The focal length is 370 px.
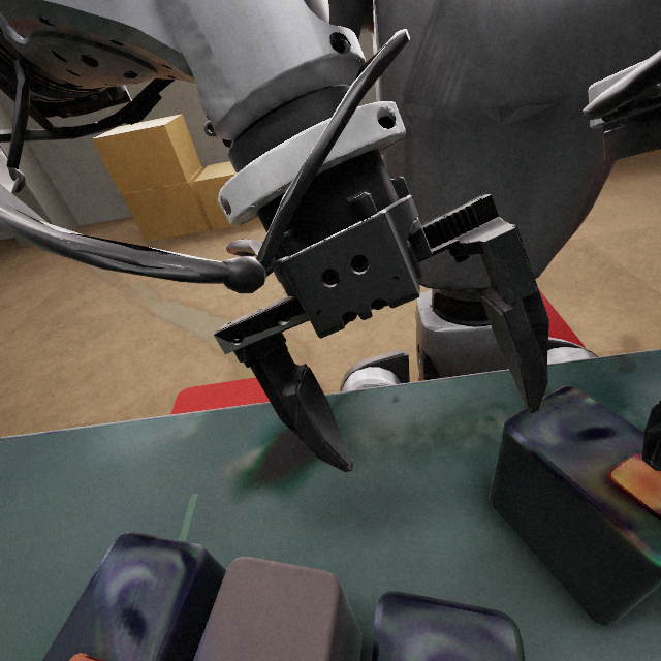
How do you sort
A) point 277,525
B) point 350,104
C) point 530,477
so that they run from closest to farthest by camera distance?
point 350,104 → point 530,477 → point 277,525

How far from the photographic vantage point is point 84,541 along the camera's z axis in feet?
0.957

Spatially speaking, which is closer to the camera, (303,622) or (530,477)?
(303,622)

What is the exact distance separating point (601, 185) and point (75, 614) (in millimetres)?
452

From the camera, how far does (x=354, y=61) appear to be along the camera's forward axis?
0.110m

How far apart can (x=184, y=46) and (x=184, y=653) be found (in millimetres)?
234

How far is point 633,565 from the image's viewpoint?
0.161m

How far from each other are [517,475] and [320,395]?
0.133 meters

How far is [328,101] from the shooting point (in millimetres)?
108

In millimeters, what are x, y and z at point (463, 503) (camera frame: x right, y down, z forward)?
(97, 126, 267)

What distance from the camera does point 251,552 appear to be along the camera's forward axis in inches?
10.43

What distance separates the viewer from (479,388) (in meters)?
0.344

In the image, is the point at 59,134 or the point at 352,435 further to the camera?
the point at 352,435

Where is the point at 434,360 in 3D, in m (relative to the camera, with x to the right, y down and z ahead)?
(0.129, 0.038, 0.456)

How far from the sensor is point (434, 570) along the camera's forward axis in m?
0.238

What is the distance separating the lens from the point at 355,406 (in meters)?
0.352

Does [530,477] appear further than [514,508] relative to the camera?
No

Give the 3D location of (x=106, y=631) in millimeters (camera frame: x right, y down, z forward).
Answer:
(-98, 133, 161)

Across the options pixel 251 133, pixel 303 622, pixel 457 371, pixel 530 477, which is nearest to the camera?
pixel 251 133

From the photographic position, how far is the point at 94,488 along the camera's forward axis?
32.9 cm

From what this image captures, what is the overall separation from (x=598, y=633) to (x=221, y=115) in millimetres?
308

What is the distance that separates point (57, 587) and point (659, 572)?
1.204ft

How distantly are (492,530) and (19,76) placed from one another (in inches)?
13.76
